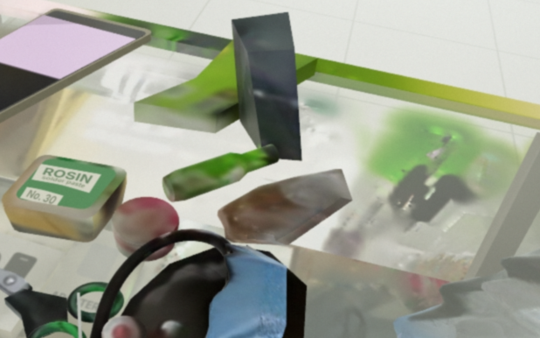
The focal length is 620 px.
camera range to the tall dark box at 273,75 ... 0.470 m
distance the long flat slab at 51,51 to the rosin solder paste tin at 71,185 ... 0.215 m
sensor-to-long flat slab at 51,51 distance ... 0.589 m
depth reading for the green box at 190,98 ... 0.538 m
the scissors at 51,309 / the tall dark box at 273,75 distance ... 0.228 m
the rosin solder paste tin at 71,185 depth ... 0.428 m
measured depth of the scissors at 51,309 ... 0.373 m
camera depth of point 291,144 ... 0.510 m
